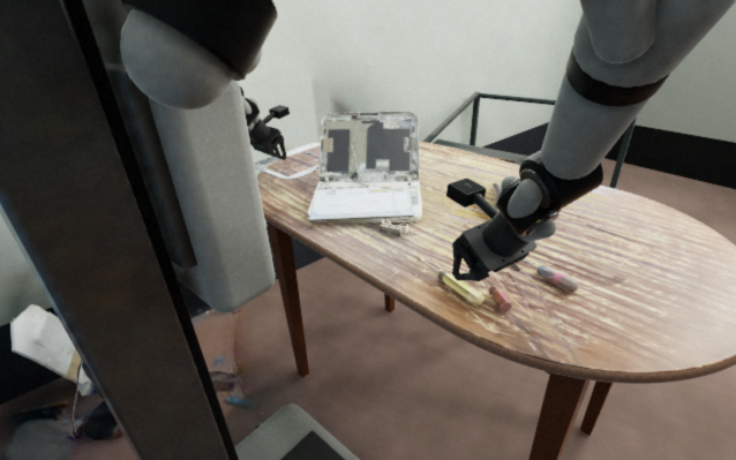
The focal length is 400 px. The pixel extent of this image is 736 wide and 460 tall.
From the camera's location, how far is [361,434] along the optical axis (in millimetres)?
1265

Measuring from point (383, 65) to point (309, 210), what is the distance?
124.2 cm

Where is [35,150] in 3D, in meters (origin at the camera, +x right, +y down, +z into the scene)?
(-0.279, -0.067, 0.339)

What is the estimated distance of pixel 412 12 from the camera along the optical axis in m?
1.912

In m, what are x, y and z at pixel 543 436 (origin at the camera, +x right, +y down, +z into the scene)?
(0.306, 0.359, 0.701)

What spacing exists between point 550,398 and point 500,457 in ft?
2.191

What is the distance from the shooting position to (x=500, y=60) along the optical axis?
8.084 feet

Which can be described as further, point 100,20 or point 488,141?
point 488,141

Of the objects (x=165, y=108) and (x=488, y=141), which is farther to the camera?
(x=488, y=141)

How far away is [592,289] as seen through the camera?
0.682 metres

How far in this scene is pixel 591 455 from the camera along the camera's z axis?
1179 millimetres

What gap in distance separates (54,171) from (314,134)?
1.511 m

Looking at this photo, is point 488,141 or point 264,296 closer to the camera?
point 264,296

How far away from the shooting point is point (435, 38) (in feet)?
6.776

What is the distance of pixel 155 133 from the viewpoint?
0.397 m

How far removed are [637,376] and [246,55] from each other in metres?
0.600

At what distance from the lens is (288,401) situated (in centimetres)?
137.6
